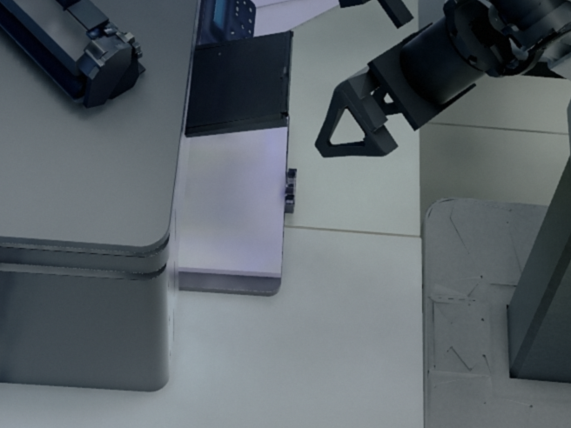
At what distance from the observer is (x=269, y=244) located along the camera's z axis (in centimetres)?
132.3

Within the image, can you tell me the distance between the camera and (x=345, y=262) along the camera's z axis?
133.9 centimetres

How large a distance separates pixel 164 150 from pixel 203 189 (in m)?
0.267

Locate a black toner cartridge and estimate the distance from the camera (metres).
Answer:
(70, 48), 1.077 metres

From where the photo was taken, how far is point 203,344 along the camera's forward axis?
1274mm

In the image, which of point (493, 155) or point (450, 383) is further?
point (493, 155)

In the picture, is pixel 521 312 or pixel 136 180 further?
pixel 521 312

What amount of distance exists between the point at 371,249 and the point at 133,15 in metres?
0.362

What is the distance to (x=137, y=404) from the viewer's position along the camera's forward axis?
48.55 inches

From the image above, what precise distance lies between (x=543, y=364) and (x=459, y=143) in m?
0.683

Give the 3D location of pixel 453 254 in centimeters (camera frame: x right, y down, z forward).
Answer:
(25.6, 6.2, 195.8)

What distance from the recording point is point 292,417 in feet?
4.053

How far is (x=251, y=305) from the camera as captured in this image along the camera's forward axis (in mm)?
1303

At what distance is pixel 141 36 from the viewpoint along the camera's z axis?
116.4 cm

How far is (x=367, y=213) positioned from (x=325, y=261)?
7.8cm

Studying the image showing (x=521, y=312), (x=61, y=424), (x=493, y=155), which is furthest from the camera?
(x=493, y=155)

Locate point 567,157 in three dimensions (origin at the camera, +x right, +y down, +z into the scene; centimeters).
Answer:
(52.7, -10.5, 239.3)

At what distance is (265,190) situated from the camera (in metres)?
1.361
